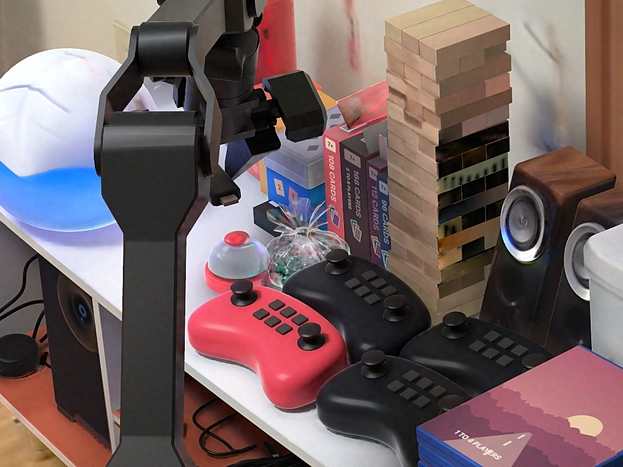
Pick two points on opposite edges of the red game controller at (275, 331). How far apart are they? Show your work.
Actual size ≈ 7.4 cm
Edges: (250, 368), (297, 299)
Apparent size = √((297 - 250)² + (368 - 299)²) = 83 px
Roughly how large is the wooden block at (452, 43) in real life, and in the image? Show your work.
Actual size ≈ 8.0 cm
Edges: (419, 55), (509, 24)
Apparent size = √((509 - 419)² + (55 - 24)²) = 95 px
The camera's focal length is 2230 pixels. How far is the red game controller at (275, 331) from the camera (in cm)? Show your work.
Depth = focal length × actual size / apparent size = 2230 × 7.4 / 83 = 198.8 cm
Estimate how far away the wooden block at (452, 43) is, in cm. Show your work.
Depth = focal length × actual size / apparent size = 2230 × 8.0 / 95 = 187.8 cm
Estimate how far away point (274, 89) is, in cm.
192.7
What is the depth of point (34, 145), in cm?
203.7
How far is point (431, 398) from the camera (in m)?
1.78
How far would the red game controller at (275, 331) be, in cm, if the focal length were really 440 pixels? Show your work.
Depth = focal length × actual size / apparent size = 440 × 7.4 / 83 = 39.2 cm
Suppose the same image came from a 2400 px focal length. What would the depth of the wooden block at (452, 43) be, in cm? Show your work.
Depth = focal length × actual size / apparent size = 2400 × 8.0 / 95 = 202.1 cm
